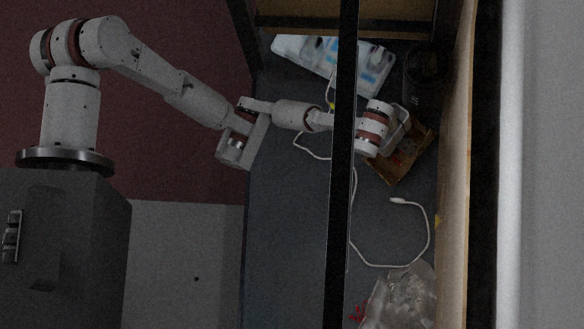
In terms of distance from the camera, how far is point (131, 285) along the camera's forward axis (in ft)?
9.092

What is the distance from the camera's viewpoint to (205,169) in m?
3.234

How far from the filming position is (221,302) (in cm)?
274.6

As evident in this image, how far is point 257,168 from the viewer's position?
2460 millimetres

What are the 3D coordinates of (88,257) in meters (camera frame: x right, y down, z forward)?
(-0.320, 0.147, 1.829)

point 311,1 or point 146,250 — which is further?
point 146,250

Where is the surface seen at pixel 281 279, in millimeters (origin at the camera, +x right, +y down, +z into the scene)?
(-21, 236, 2401)

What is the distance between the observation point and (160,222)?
2802 millimetres

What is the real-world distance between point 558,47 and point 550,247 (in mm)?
207

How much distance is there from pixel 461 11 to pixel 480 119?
8.72 inches

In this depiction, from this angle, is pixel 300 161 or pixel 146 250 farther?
pixel 146 250

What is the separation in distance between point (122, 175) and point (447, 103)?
1.188m

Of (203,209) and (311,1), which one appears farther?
(203,209)

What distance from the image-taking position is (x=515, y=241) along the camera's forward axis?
1.526 meters

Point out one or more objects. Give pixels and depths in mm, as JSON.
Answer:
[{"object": "white charging cable", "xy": [400, 199], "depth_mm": 2411}, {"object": "black cylinder", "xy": [428, 100], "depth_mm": 2328}]

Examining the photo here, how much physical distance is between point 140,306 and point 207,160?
0.608 meters

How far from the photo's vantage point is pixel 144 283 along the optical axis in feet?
9.089

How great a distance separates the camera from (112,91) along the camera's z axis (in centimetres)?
330.8
